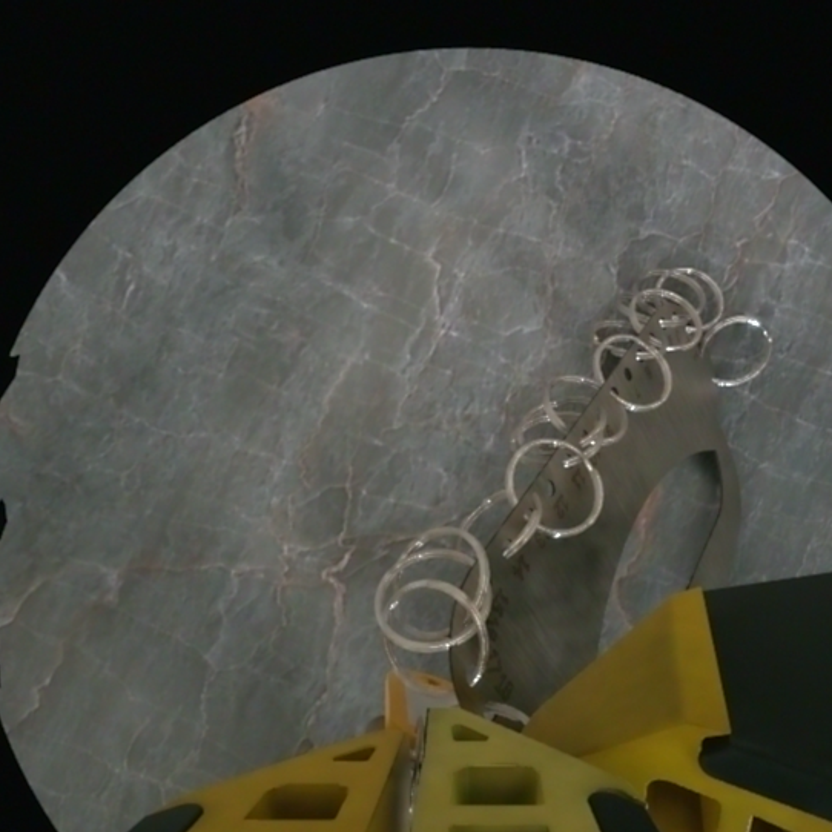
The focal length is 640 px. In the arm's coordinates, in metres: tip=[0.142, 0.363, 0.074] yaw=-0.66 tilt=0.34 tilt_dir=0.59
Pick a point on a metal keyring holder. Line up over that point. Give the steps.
Metal keyring holder: pixel (515, 642)
Spot straight below the gripper: (413, 687)
Offset right in the picture ≈ 0.020 m
Offset up in the picture ≈ 0.008 m
Picture right, in the arm's axes = (cos(yaw), sin(yaw)) = (cos(-0.66), sin(-0.66)) = (0.790, -0.613)
Picture up, in the arm's axes = (-sin(yaw), cos(yaw)) = (0.613, 0.790)
Move = offset right * picture right + offset up * picture up = 0.020 * (0.790, -0.613) + 0.008 * (0.613, 0.790) = (0.021, -0.006) m
Target = tip + move = (0.142, 0.363) + (0.021, -0.006) = (0.163, 0.357) m
Length of the move = sqrt(0.021^2 + (-0.006)^2) = 0.022 m
Lined up before the move (within 0.02 m)? 0.022 >= 0.02, so no
